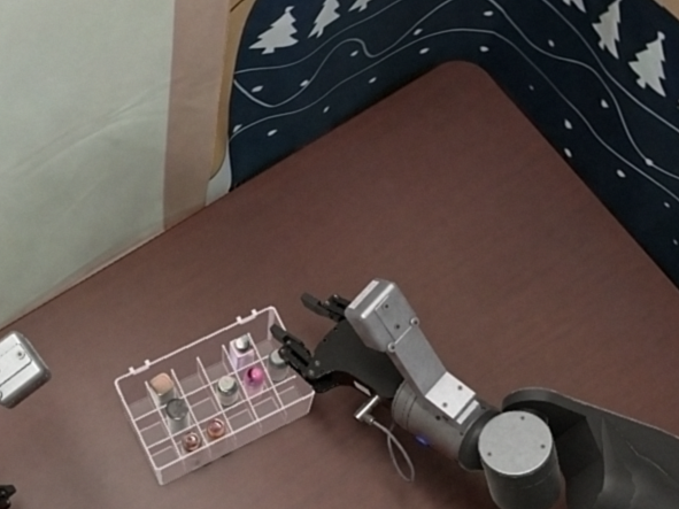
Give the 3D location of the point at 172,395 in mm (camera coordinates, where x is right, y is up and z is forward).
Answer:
(-167, -142, 1200)

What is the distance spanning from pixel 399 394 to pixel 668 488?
0.228 m

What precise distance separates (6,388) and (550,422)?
1.460ft

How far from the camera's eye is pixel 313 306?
44.56 inches

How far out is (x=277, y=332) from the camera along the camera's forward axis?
111.8 centimetres

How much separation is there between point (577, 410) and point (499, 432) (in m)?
0.073

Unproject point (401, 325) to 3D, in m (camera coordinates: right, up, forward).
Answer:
(0.049, -0.057, 0.959)

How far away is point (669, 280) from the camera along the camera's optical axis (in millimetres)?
1358

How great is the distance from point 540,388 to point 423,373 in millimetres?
99

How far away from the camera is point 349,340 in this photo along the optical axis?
1087 mm

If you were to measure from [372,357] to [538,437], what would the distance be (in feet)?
0.575

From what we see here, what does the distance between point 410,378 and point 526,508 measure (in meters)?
0.142

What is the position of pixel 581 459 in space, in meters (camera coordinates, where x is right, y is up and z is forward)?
(0.199, -0.169, 1.004)

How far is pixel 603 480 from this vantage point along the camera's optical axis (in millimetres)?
969

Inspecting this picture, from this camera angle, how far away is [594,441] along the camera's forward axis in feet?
3.243

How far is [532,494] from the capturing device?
3.180 ft

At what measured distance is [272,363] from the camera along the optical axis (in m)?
1.202

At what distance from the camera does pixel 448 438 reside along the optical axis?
39.36 inches
